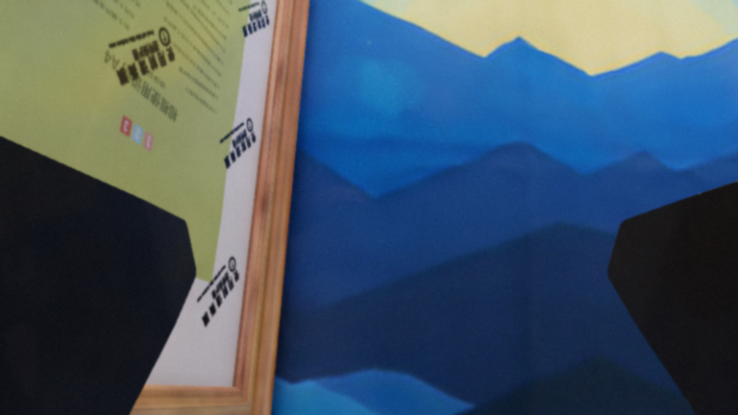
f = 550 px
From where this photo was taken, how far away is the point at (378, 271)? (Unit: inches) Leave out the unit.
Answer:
13.2
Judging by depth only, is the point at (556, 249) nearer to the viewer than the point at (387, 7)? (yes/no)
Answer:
yes
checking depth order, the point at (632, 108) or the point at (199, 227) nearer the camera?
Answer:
point at (199, 227)
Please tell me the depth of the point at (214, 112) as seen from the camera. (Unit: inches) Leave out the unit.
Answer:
10.8
